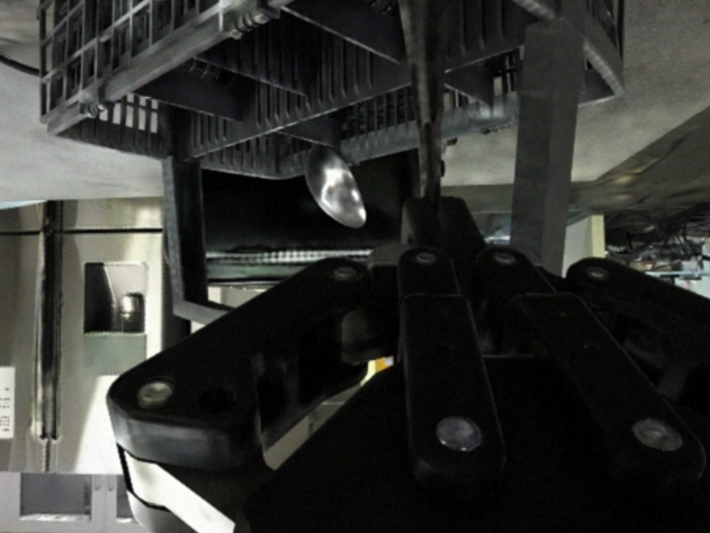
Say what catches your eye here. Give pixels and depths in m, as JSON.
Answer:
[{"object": "spoon", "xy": [334, 185], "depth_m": 0.336}]

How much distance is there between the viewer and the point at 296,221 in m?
0.465

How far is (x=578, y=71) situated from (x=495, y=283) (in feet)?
0.327

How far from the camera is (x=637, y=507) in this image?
7.2cm

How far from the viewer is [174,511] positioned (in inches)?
3.40

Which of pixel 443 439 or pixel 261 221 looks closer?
pixel 443 439

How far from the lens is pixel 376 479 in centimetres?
7.5

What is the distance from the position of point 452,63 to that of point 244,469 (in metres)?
0.164

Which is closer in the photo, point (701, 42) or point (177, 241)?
point (177, 241)

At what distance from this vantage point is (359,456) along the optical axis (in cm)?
7.8

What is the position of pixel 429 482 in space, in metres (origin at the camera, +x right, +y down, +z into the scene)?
(0.009, 0.027, 0.071)

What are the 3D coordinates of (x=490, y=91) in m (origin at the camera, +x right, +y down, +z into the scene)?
(0.064, -0.082, 0.269)

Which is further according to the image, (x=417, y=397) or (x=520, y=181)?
(x=520, y=181)

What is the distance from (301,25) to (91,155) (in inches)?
23.94

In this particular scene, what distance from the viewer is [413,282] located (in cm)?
11.5

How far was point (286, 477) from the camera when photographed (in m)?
0.076

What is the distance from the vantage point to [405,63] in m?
0.216

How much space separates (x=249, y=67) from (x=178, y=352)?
0.163m
